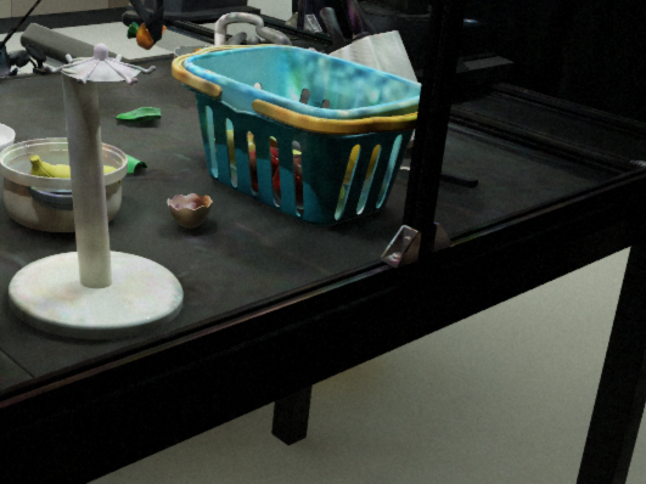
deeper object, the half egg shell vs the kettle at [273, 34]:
the kettle
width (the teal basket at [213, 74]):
22cm
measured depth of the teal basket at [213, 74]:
102cm
